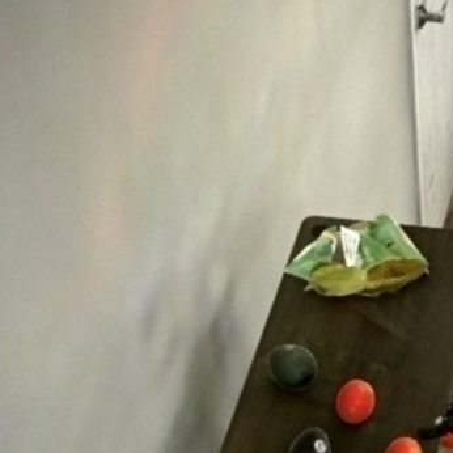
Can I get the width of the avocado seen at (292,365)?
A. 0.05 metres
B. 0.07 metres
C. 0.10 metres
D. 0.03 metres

B. 0.07 metres

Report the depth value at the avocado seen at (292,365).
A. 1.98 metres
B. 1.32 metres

A. 1.98 metres

